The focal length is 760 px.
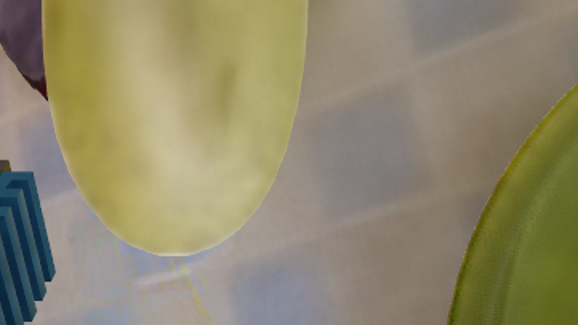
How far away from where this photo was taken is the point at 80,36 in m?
0.136

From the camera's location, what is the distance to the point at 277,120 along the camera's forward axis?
0.144 m

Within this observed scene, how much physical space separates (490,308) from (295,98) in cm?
15.7

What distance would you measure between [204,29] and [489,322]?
0.605 feet

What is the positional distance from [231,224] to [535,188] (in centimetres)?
16.1

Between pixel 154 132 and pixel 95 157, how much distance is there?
0.013 meters

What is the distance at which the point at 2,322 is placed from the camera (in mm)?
87

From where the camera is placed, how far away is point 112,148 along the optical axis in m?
0.134

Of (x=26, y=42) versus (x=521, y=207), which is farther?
(x=26, y=42)

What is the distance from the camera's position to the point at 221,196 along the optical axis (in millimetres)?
139

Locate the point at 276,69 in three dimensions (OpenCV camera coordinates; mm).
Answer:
(-2, -17, 143)

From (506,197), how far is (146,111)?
7.00 inches

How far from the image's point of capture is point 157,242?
14.2 cm

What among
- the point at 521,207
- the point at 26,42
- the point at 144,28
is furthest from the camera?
the point at 26,42

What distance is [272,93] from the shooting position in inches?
5.60

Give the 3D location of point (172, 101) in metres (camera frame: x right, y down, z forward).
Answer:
(-0.020, -0.011, 0.132)

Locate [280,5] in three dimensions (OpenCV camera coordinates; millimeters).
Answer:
(-1, -30, 144)

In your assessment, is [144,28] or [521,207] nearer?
[144,28]

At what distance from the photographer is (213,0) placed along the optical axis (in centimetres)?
13.5

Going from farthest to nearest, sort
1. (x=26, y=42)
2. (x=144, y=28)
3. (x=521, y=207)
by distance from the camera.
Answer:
(x=26, y=42)
(x=521, y=207)
(x=144, y=28)

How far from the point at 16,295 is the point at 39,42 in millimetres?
408

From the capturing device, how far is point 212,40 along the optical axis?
0.440 feet

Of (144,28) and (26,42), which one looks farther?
(26,42)
